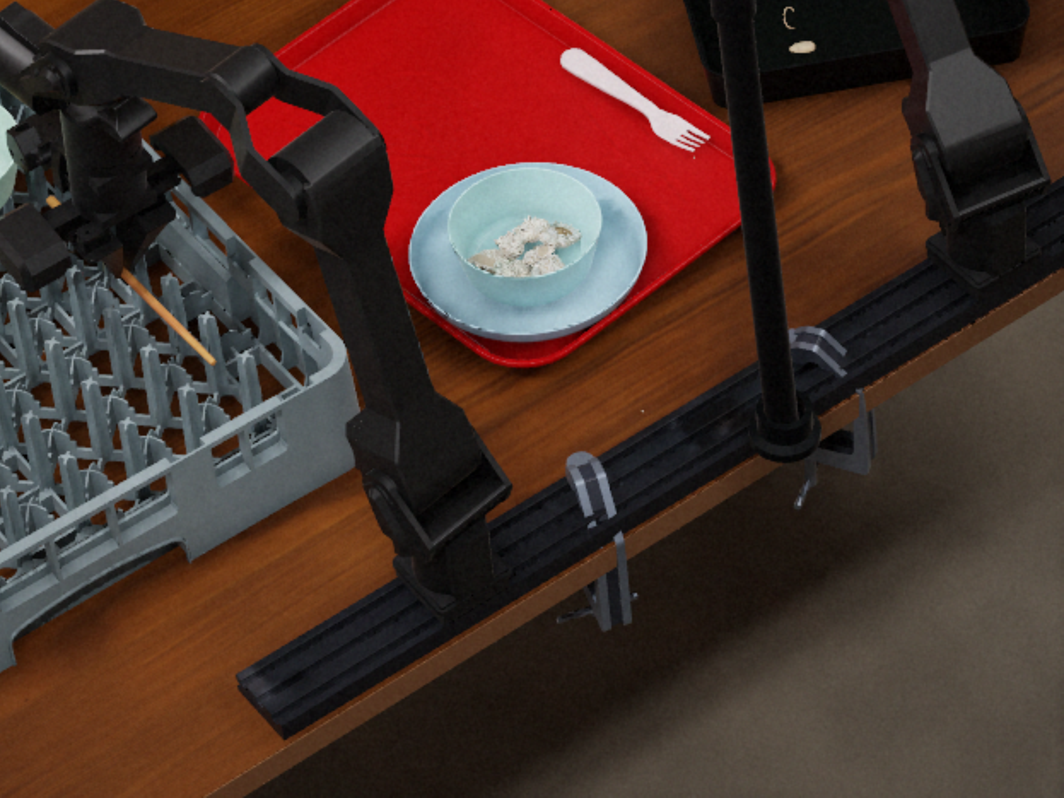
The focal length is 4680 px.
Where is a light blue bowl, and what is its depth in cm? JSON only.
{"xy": [484, 212], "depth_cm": 364.8}
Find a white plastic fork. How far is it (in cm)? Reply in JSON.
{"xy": [578, 65], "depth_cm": 377.8}
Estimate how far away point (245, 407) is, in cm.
351.5
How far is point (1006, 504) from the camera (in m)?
4.436
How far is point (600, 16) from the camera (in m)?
3.830
